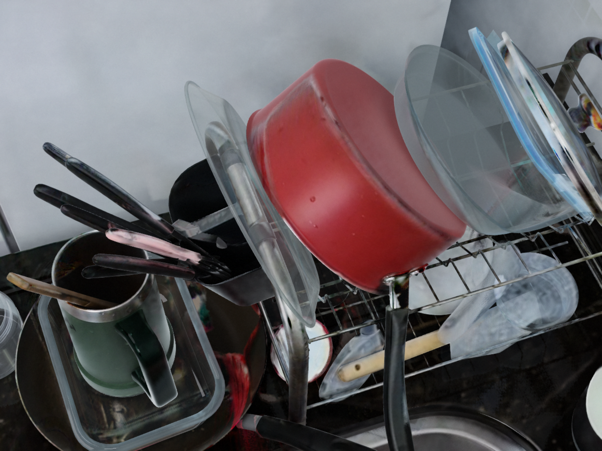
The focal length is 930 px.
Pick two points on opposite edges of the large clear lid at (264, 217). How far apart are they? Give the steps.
True span ~ 21.3 cm
Endpoints: (195, 82), (316, 320)
Apparent span = sqrt((316 - 195)**2 + (320 - 82)**2) = 267 px
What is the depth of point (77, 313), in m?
0.801
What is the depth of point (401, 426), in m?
0.752
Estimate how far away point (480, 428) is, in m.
0.960
